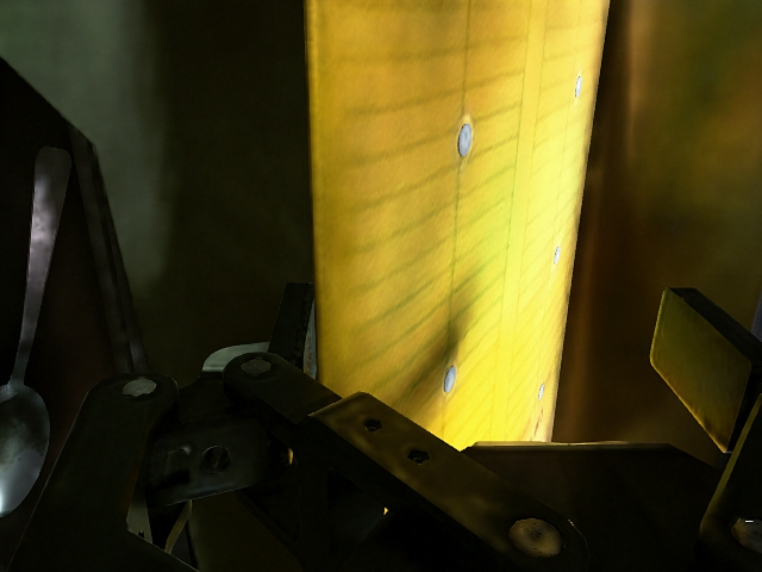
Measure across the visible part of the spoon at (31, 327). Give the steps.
True size ≈ 16.2 cm
Opposite edges: (17, 506), (46, 146)
Size in pixels = √((46 - 17)² + (506 - 146)²) = 361 px
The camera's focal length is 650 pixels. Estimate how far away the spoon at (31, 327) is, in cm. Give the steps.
Distance = focal length × true size / size in pixels = 650 × 16.2 / 361 = 29.2 cm
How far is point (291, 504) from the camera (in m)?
0.113
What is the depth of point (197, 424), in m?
0.106
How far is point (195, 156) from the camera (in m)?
0.192
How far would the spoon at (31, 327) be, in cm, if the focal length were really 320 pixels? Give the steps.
Distance = focal length × true size / size in pixels = 320 × 16.2 / 361 = 14.4 cm
